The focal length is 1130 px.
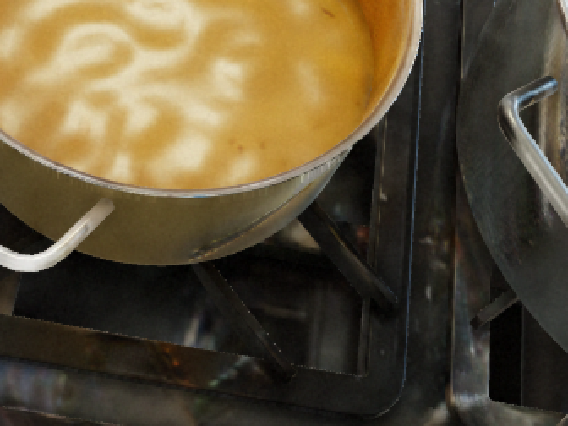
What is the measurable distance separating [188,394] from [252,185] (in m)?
0.147

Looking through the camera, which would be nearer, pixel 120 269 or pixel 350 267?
pixel 350 267

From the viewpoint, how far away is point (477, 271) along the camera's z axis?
666 mm

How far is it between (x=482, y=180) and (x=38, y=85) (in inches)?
9.80

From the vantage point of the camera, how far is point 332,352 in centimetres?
77.7

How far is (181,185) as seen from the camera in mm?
575

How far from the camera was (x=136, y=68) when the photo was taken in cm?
60.1

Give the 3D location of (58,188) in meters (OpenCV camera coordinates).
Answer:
(-0.106, -0.012, 0.530)

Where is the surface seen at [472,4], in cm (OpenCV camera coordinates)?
(12.8, -14.1, 75.9)

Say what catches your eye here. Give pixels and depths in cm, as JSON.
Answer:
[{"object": "black metal stove", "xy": [54, 347], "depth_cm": 59.8}]

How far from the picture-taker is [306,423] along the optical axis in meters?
0.614

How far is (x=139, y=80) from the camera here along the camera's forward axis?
1.962ft

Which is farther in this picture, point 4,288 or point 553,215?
point 4,288

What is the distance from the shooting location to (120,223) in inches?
21.66

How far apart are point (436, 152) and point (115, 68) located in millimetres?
219

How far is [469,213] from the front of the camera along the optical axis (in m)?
0.683

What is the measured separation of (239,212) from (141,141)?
70 mm
